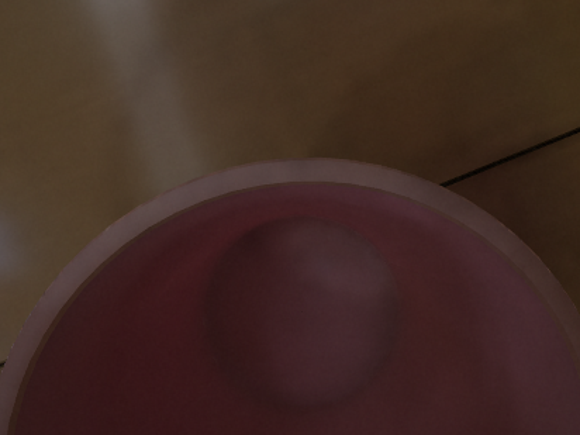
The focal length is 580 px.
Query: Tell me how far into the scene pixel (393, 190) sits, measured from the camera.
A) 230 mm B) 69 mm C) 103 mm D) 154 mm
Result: B) 69 mm
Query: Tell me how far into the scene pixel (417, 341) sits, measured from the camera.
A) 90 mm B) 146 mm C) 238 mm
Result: B) 146 mm
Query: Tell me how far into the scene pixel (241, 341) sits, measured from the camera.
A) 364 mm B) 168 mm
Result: B) 168 mm
